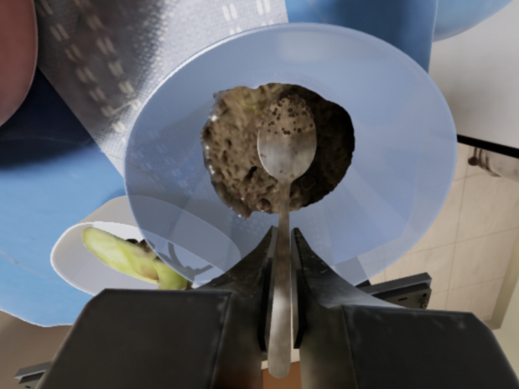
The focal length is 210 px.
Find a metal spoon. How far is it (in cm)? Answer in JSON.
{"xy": [279, 140], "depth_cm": 15.6}
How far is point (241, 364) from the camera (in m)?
0.044
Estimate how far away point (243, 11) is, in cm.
13.8
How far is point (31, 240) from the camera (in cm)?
22.0
